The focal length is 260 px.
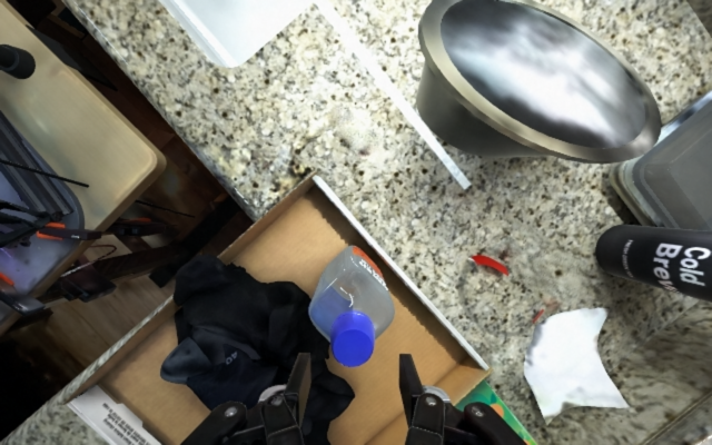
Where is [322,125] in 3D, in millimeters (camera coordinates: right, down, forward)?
(-44, -125, 336)

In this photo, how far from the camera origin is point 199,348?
310 millimetres

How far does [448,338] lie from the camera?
354 millimetres

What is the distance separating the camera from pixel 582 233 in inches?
13.89

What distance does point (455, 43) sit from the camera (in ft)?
0.600

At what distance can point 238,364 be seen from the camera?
0.300m

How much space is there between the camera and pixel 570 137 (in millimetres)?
178

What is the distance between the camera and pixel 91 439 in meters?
0.358

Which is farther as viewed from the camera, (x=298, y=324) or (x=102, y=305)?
(x=102, y=305)

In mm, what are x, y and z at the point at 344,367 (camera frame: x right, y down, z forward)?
(-16, 197, 353)

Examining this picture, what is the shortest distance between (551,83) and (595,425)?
0.419 metres

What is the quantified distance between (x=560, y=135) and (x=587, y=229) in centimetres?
25.9

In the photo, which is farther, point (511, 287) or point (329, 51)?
point (511, 287)

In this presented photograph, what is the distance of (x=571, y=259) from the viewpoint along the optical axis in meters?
0.355

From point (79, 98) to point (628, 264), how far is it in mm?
797

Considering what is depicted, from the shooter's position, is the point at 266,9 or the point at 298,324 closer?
the point at 298,324

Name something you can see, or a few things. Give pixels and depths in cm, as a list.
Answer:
- crumpled white tissue (571, 339): 35.2 cm
- dark bottle (670, 255): 27.1 cm
- container (619, 170): 33.1 cm

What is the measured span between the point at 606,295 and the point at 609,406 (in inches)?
5.53
